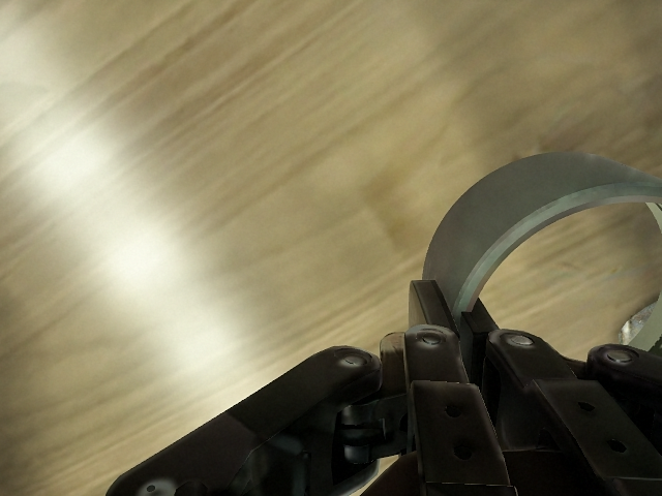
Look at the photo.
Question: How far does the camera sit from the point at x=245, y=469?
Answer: Somewhere near 9.1 centimetres.

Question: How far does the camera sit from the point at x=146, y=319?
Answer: Somewhere near 29.0 centimetres.

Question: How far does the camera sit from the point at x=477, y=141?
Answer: Somewhere near 26.2 centimetres.

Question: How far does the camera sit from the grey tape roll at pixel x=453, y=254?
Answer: Somewhere near 15.7 centimetres.

